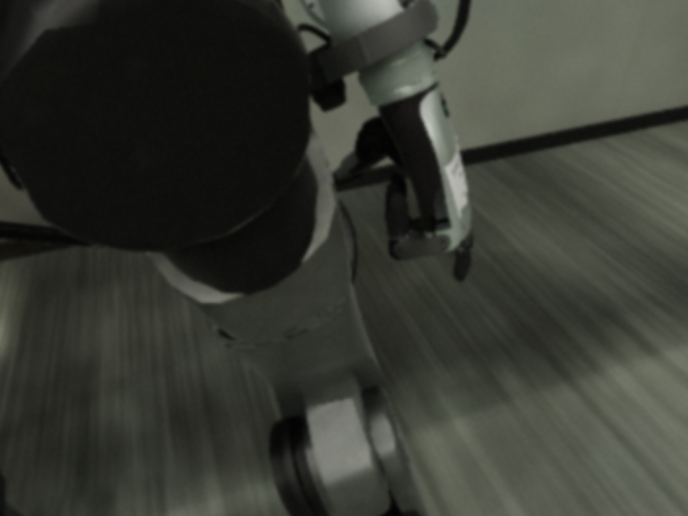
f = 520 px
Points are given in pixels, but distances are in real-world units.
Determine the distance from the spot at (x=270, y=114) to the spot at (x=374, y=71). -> around 14.9 centimetres
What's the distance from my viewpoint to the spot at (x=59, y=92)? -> around 11.2 centimetres
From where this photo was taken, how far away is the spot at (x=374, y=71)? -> around 27.5 centimetres
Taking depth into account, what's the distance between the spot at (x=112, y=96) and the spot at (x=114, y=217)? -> around 3.8 centimetres
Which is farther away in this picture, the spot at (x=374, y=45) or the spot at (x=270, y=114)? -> the spot at (x=374, y=45)
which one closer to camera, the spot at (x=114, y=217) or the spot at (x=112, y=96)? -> the spot at (x=112, y=96)
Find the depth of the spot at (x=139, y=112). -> around 12.5 centimetres
